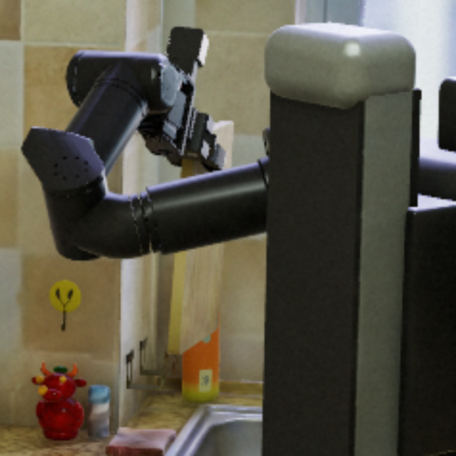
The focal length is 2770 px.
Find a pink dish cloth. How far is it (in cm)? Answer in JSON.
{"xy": [154, 441], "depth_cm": 387.5}
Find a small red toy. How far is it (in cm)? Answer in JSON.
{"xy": [54, 387], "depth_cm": 389.3}
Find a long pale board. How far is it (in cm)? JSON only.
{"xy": [200, 276], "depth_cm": 383.6}
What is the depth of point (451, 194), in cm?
303.4
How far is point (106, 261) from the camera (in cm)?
392.5
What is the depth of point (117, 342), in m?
3.94
